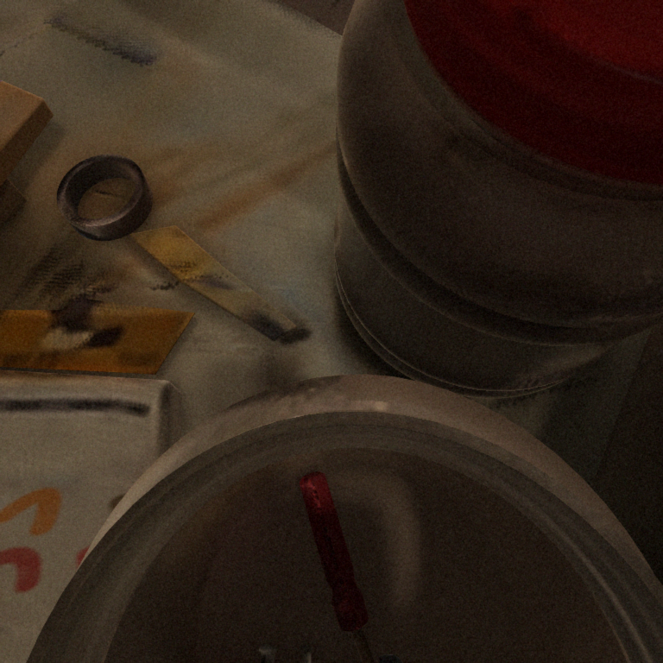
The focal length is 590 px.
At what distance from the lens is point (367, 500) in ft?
0.933

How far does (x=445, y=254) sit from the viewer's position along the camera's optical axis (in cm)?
16.7

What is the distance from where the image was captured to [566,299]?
161 mm

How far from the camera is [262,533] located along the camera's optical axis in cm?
27.9

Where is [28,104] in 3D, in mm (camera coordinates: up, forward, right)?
(124, 322, -165)

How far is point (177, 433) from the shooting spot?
291 mm

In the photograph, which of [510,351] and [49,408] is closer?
[510,351]

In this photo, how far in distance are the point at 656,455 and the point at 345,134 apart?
17.5 centimetres

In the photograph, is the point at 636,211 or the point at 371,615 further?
the point at 371,615

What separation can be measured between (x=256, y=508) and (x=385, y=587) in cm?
6.9

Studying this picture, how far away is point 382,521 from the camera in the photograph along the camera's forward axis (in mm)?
281

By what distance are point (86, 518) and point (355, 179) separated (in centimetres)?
18.9

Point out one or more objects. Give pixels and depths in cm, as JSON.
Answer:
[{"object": "flat yellow-brown strip", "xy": [165, 252], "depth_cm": 32.8}, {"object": "dark brown ring", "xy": [104, 231], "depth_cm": 32.7}, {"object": "red screwdriver", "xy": [348, 614], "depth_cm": 23.2}]

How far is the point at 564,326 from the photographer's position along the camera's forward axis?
17.9 cm

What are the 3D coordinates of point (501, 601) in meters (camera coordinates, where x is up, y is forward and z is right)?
(-0.120, 0.263, 0.076)

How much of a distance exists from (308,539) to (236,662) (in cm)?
6.1

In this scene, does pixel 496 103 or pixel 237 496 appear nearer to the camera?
pixel 496 103

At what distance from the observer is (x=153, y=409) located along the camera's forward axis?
27.7 centimetres
